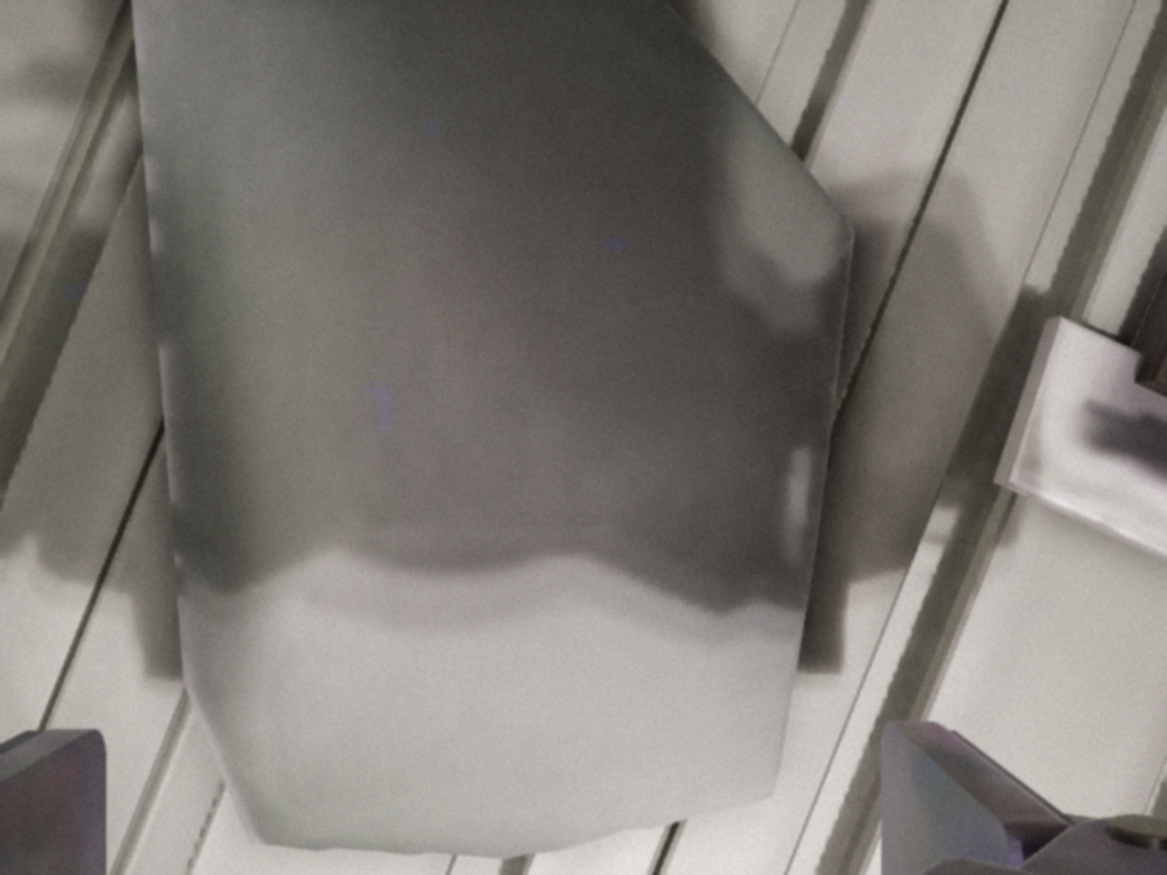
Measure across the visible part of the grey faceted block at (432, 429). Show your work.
Physical size ≈ 8.9 cm
Edge pixels: (166, 429), (831, 429)
Apparent size = 831 - 166 = 665 px
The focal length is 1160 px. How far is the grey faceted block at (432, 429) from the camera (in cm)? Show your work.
Distance from the camera = focal length × physical size / apparent size = 1160 × 8.9 / 665 = 15.5 cm
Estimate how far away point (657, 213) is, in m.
0.150
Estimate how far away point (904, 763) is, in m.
0.117
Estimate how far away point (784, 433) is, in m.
0.152
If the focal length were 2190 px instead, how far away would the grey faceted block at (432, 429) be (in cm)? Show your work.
Distance from the camera = focal length × physical size / apparent size = 2190 × 8.9 / 665 = 29.3 cm
